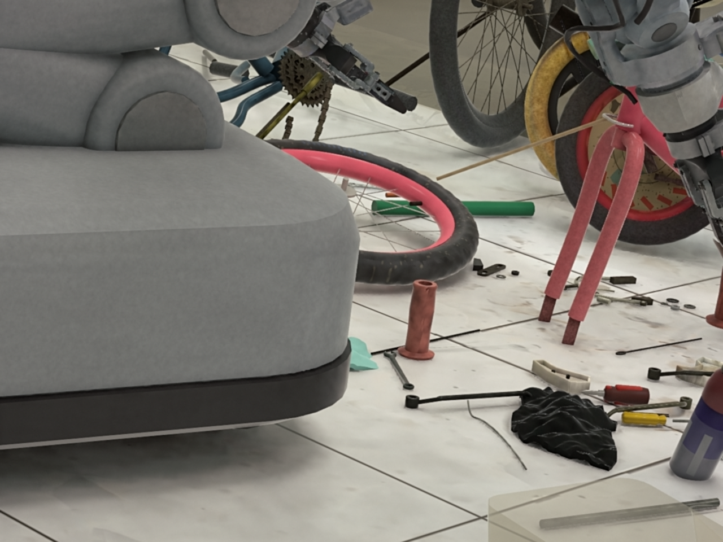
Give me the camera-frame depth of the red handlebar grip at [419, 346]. Roughly 2.60 m
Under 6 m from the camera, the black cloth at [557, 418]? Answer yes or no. Yes
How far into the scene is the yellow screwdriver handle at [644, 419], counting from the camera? Roughly 2.47 m
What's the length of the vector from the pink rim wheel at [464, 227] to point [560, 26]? Roughly 0.62 m
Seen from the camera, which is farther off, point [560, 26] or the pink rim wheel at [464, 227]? Point [560, 26]
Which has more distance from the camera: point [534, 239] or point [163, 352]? Point [534, 239]
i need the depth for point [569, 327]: Roughly 2.72 m
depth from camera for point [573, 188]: Roughly 3.19 m
